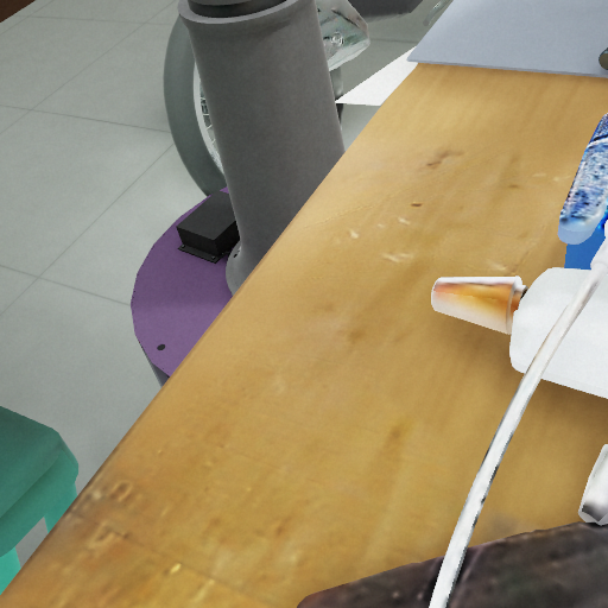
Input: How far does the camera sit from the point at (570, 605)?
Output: about 15.3 cm
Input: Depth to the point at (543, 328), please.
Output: about 18.8 cm
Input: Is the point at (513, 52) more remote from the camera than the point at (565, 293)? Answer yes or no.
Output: yes
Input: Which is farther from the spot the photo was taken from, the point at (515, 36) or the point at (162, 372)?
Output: the point at (162, 372)
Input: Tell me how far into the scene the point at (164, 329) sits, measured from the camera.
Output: about 106.0 cm
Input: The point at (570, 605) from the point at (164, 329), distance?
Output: about 94.5 cm
